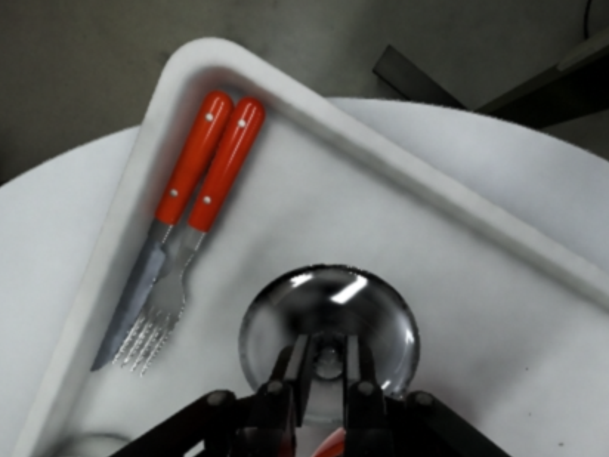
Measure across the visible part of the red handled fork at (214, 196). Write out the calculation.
True size ≈ 19.3 cm
Opposite edges: (130, 371), (260, 102)
Size in pixels = √((260 - 130)² + (371 - 102)²) = 299 px
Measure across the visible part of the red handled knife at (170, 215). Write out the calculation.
True size ≈ 19.9 cm
Opposite edges: (107, 363), (224, 91)
Size in pixels = √((224 - 107)² + (363 - 91)²) = 296 px
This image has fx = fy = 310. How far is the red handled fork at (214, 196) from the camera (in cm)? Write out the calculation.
Depth = focal length × true size / size in pixels = 310 × 19.3 / 299 = 20.0 cm
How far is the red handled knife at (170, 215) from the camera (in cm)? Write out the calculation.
Depth = focal length × true size / size in pixels = 310 × 19.9 / 296 = 20.8 cm
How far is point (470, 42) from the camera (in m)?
0.831
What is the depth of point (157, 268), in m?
0.202
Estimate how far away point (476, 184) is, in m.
0.207
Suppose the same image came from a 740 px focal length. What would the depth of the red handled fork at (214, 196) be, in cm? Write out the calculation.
Depth = focal length × true size / size in pixels = 740 × 19.3 / 299 = 47.8 cm
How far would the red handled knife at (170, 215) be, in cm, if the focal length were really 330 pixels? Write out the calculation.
Depth = focal length × true size / size in pixels = 330 × 19.9 / 296 = 22.2 cm
